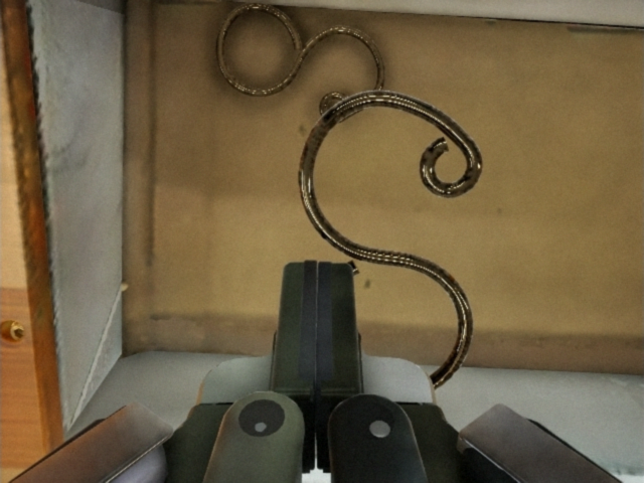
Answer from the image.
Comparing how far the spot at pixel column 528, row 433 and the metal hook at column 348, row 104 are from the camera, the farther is the metal hook at column 348, row 104.
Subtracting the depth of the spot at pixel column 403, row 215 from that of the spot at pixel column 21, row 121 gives -10 centimetres.
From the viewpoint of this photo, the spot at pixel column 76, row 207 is 18 centimetres away.
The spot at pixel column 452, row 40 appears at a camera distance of 23 centimetres.
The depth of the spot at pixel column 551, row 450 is 7 centimetres.
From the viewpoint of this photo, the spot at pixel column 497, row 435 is 7 centimetres away.
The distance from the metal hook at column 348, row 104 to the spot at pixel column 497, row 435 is 7 centimetres.
